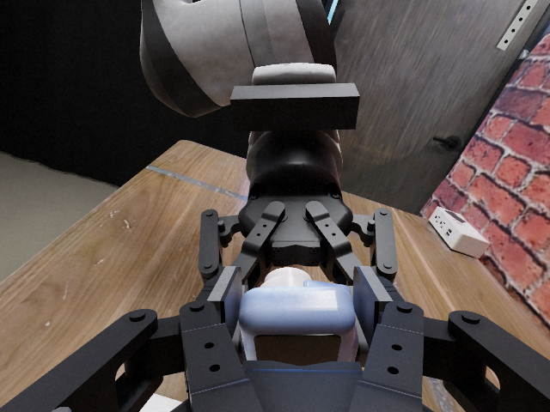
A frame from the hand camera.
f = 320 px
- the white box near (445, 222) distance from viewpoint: 76.8 cm
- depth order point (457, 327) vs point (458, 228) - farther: point (458, 228)
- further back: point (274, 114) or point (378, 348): point (274, 114)
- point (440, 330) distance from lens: 10.5 cm
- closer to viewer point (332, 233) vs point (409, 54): point (332, 233)
